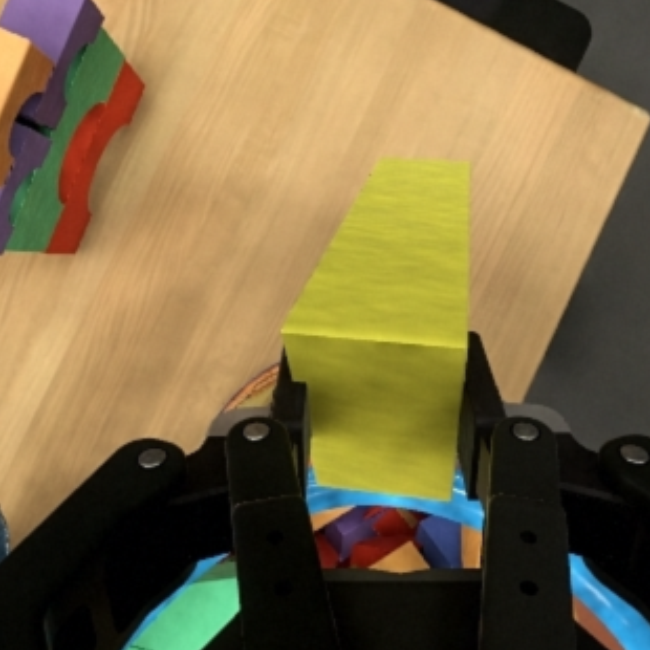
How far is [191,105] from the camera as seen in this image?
1.794 feet

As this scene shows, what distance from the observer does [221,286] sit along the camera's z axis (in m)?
0.563

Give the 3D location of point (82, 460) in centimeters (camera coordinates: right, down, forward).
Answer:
(-19.4, 10.7, 56.9)

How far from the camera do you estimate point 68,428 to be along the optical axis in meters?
0.566

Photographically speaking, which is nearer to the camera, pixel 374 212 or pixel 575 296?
pixel 374 212

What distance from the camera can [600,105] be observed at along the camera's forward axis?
0.569 metres

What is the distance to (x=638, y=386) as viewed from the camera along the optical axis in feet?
5.373

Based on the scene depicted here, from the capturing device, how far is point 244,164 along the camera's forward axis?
0.554 m

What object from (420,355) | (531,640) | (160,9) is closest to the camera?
(531,640)

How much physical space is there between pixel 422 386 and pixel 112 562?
68 millimetres

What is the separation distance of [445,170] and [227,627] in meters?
0.193

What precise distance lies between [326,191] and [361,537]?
274 millimetres

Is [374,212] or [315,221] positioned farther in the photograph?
[315,221]

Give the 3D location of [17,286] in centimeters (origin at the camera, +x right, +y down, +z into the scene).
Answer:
(-24.4, -3.2, 55.2)

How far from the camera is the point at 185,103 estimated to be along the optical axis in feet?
1.792

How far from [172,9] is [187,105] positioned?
7.9 centimetres

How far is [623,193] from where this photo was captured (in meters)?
1.590
